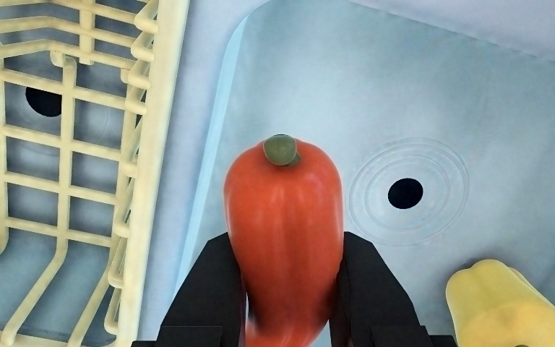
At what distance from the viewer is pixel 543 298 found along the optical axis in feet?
0.667

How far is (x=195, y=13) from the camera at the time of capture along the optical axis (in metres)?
0.125

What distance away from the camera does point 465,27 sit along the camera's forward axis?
4.99 inches

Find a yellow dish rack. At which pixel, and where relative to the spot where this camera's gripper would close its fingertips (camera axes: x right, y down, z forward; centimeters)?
[152,118], offset (-4.0, -4.2, 0.6)

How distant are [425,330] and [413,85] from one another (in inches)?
5.19

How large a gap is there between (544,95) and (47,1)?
0.204 m

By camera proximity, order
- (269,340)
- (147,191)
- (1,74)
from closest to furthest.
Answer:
1. (269,340)
2. (147,191)
3. (1,74)

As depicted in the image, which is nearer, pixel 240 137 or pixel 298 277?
pixel 298 277

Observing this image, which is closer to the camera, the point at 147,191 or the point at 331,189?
the point at 331,189

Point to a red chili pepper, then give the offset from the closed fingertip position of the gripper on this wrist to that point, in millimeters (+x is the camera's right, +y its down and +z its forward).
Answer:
(300, 214), offset (2, -18, -38)

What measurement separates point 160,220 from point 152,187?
1.9cm

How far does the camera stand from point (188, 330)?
8.7 cm

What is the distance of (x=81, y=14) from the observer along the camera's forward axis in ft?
0.517

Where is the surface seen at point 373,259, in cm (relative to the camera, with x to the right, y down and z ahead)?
(2.4, 2.1, 10.9)

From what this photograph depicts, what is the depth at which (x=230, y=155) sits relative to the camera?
0.692 feet

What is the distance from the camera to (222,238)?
0.117 meters

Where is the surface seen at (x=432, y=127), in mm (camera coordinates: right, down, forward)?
(71, -21, 204)

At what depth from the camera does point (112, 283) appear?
0.166 metres

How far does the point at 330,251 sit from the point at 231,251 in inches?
1.09
